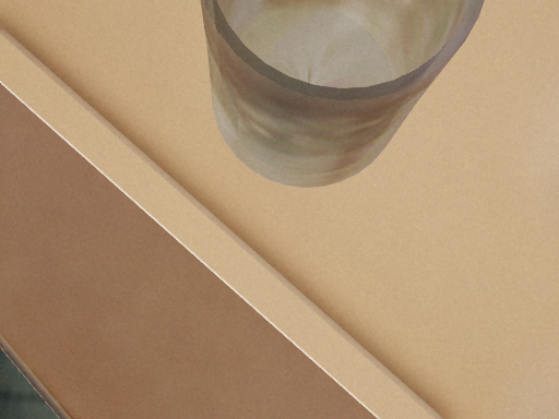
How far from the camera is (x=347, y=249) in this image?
548 millimetres

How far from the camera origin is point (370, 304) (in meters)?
0.55

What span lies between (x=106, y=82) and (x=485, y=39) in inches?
4.79

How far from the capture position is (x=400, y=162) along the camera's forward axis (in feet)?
1.81

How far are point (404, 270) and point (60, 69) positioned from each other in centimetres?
12.5

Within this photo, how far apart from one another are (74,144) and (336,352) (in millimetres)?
103

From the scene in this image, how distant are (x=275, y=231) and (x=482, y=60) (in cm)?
8.7

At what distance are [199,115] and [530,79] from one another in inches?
4.18

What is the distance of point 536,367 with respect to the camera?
544 millimetres

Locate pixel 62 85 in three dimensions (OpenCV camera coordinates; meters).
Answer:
(-0.068, -0.039, 0.547)

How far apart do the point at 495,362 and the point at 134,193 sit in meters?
0.12

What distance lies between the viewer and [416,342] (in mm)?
544

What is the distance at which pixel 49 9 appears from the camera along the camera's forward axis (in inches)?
21.90

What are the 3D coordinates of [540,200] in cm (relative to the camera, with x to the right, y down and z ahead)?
(8.3, -0.3, 55.3)

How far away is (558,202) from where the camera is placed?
55.3cm

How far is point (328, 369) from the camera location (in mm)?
532

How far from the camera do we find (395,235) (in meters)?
0.55

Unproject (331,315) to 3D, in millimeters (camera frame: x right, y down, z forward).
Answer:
(16, 33, 544)
